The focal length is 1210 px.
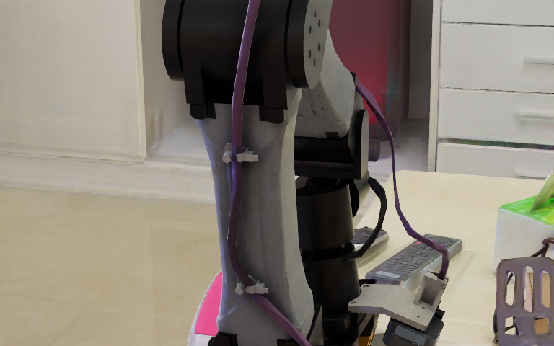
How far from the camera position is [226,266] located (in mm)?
830

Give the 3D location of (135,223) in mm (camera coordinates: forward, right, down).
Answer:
(2825, -331, 119)

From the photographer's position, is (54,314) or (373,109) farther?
(54,314)

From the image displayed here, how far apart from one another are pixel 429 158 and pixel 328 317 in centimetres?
179.3

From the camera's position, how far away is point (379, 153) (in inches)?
118.14

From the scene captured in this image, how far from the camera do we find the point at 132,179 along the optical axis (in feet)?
9.844

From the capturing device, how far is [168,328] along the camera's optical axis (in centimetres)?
228.0

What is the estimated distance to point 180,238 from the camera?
2.728 m

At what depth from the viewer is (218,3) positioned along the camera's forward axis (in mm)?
743

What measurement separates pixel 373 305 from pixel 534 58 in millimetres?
1704

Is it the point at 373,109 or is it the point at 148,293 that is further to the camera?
the point at 148,293

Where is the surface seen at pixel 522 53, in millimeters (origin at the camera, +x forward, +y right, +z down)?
(2628, 533, -259)

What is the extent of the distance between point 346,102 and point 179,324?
55.46 inches

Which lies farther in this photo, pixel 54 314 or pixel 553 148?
pixel 553 148

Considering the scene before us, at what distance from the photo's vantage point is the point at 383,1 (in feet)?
9.389

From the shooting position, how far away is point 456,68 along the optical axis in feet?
8.783

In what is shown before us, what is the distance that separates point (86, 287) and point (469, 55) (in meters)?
0.968
